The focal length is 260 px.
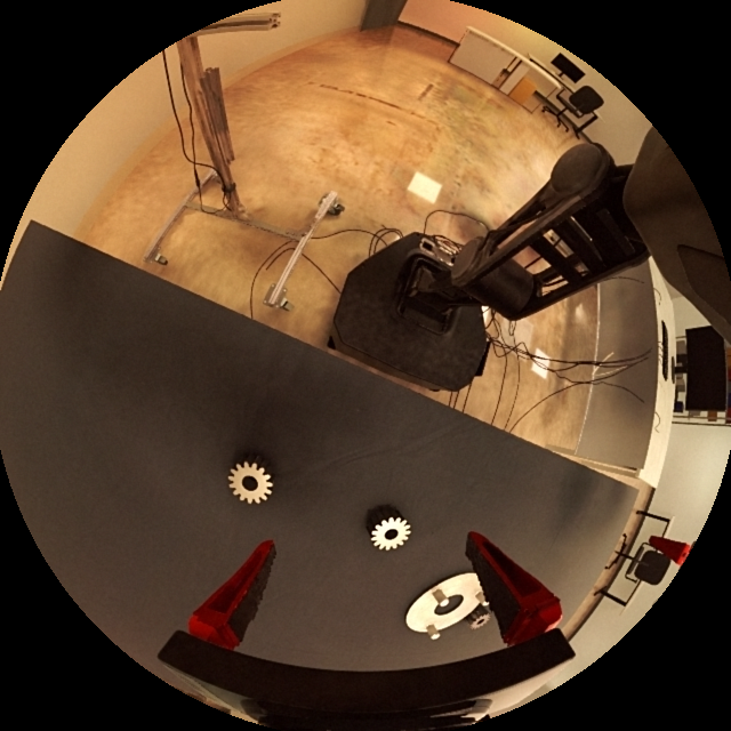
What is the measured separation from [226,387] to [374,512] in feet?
0.652

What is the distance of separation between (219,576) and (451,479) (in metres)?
0.308

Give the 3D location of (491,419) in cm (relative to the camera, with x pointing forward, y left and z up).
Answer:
(131.2, -70.9, -30.5)

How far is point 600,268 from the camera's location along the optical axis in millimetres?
277

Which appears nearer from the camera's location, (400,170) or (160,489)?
(160,489)

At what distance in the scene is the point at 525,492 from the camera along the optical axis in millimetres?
295

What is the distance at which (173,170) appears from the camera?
968 mm

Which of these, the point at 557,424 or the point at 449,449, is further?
the point at 557,424

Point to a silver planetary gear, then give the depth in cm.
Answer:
(394, 524), 22.5 cm

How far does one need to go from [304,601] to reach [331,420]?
0.810ft

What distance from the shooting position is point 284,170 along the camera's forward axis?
1.128 meters

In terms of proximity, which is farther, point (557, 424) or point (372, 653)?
point (557, 424)

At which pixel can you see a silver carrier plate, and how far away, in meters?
(426, 603), 0.246 meters

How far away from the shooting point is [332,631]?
0.734 ft

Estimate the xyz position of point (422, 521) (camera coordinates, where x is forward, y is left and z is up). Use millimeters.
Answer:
(258, -66, -182)

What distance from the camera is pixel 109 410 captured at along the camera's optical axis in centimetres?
18.7

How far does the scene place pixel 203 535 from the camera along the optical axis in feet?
0.669

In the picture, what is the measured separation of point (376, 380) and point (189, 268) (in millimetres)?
1257

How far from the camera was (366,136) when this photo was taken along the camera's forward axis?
1252mm
